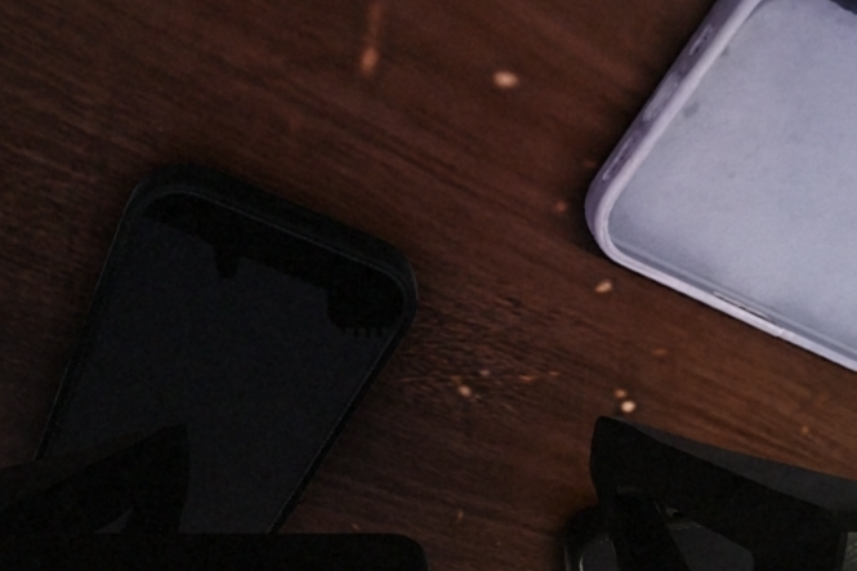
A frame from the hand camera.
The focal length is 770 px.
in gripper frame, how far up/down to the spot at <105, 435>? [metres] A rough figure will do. Down by 0.02 m
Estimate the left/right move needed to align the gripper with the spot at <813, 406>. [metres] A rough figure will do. Right by 0.13 m
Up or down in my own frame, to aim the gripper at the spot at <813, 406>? Down
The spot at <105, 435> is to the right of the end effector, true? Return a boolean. False
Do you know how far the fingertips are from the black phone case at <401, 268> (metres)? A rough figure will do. About 0.05 m
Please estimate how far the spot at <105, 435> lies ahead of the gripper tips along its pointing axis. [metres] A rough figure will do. About 0.05 m
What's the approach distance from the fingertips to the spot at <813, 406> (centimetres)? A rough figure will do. About 6 cm
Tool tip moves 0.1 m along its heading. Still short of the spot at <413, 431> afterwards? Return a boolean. False
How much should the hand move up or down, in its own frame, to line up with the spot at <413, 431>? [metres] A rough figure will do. Down by 0.03 m
